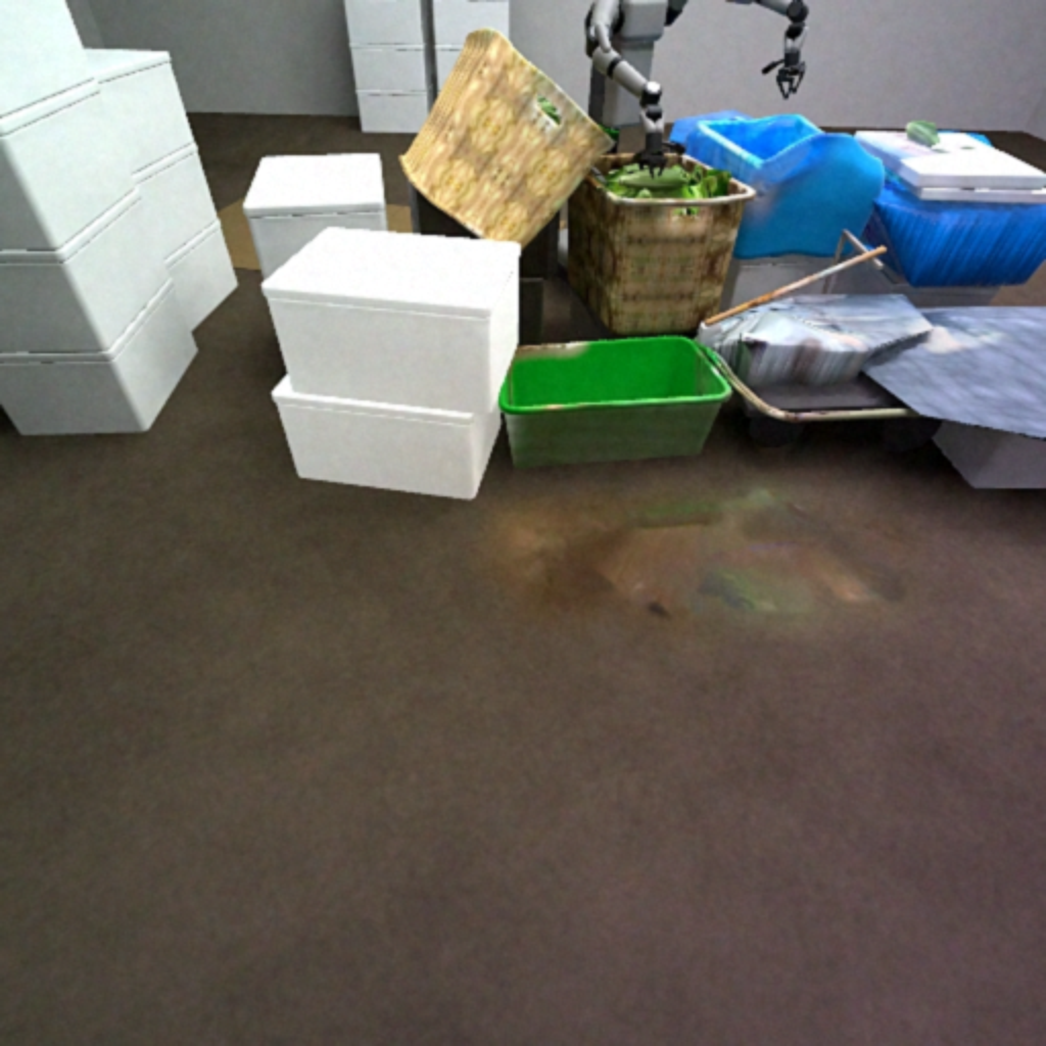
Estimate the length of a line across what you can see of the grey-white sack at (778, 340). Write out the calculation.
Real size: about 64.5 cm
Edge pixels: (703, 343), (915, 337)
Size in pixels = sqrt((915 - 703)^2 + (343 - 337)^2) = 212 px
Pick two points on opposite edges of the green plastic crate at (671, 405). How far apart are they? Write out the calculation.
Real size: about 69.7 cm
Edge pixels: (498, 408), (731, 391)
Size in pixels = sqrt((731 - 498)^2 + (408 - 391)^2) = 234 px
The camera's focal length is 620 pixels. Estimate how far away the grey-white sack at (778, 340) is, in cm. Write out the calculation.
Distance from the camera = focal length * real size / size in pixels = 620 * 64.5 / 212 = 188.6 cm
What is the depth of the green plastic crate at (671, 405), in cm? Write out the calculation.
Distance from the camera = focal length * real size / size in pixels = 620 * 69.7 / 234 = 184.7 cm
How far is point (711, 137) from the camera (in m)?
2.287
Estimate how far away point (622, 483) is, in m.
1.912
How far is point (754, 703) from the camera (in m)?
1.372
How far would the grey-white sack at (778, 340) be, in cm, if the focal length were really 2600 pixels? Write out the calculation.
Distance from the camera = focal length * real size / size in pixels = 2600 * 64.5 / 212 = 791.0 cm
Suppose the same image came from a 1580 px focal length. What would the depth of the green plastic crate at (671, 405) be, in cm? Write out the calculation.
Distance from the camera = focal length * real size / size in pixels = 1580 * 69.7 / 234 = 470.6 cm
